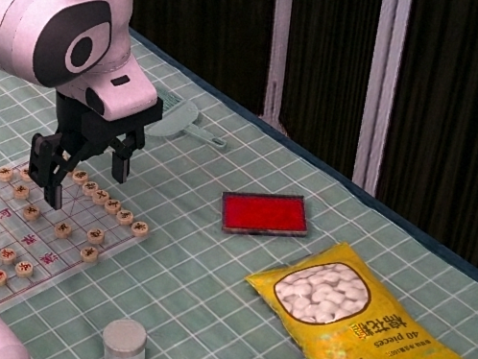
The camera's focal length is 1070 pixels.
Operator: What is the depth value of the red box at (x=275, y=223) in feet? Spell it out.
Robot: Five feet
